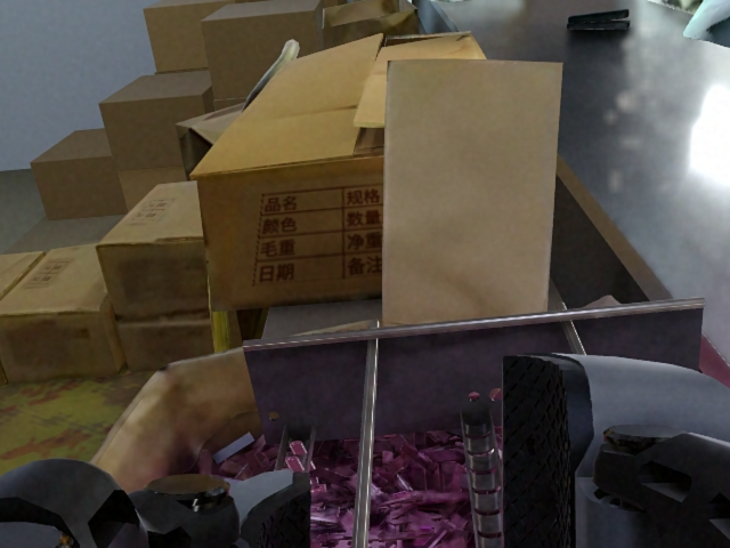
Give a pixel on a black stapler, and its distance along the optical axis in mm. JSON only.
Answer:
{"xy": [582, 23], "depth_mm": 1316}

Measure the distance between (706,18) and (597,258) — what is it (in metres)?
0.33

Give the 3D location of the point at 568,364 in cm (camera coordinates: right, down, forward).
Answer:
(2.4, 1.1, 8.4)

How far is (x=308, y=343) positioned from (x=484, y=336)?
0.08 m

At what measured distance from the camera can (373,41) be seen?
114.3 centimetres

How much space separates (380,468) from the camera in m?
0.37

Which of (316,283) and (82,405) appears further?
(82,405)

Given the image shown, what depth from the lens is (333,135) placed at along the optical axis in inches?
30.00

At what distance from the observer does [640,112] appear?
0.79 metres

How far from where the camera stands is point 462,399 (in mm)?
342

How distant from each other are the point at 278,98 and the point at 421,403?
696mm

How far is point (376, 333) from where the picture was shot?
12.54 inches

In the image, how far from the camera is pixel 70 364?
1769 mm

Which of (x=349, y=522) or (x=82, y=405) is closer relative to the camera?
(x=349, y=522)

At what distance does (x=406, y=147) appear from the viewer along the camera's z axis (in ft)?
1.47

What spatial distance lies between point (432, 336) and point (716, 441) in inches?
10.70

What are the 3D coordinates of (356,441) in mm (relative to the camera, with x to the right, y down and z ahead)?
(-4, 88, 379)

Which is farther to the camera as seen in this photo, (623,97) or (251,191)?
(623,97)
